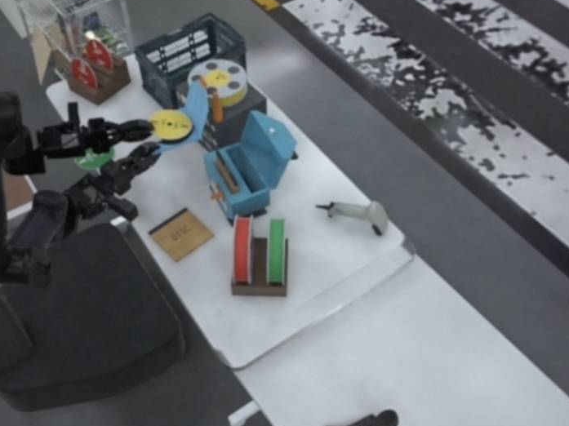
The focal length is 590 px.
the disc sleeve at (168, 234) vs the wire rack at (75, 54), which is further away
Answer in JSON.
=> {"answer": "wire rack"}
What distance separates the dark plastic crate at (159, 93) from the camera? Give it in cm. Answer in JSON.
=> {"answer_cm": 188}
How far from the camera would you say the red reel at (241, 250) is? Give it in cm. Answer in JSON.
=> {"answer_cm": 138}
Is the surface at (525, 271) further back in the scene than the disc rack at (104, 75)? Answer in JSON.
=> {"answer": true}
need distance the dark plastic crate at (159, 93) to the disc sleeve at (168, 234)
Give it in cm. Answer in JSON.
=> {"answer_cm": 53}
For this photo, is the surface at (245, 253) or the case at (270, 148) closer to the camera? Answer in JSON.
=> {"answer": "surface at (245, 253)"}
